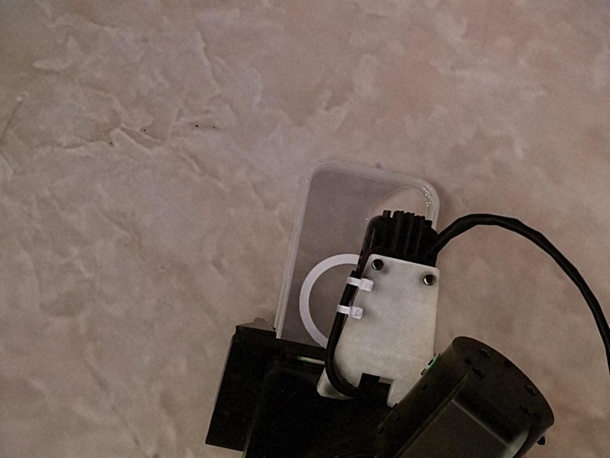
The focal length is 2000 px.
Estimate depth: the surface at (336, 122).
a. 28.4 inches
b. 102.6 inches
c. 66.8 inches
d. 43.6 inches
d

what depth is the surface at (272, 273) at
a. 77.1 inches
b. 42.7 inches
b

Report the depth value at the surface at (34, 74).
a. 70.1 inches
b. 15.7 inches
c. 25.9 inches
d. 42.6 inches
d

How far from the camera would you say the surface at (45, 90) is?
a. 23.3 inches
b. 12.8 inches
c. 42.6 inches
c

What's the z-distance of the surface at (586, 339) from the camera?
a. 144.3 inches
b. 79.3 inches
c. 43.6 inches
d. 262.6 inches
c

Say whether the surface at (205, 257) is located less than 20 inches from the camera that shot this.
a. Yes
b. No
b

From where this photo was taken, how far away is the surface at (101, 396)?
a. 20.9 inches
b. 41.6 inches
b

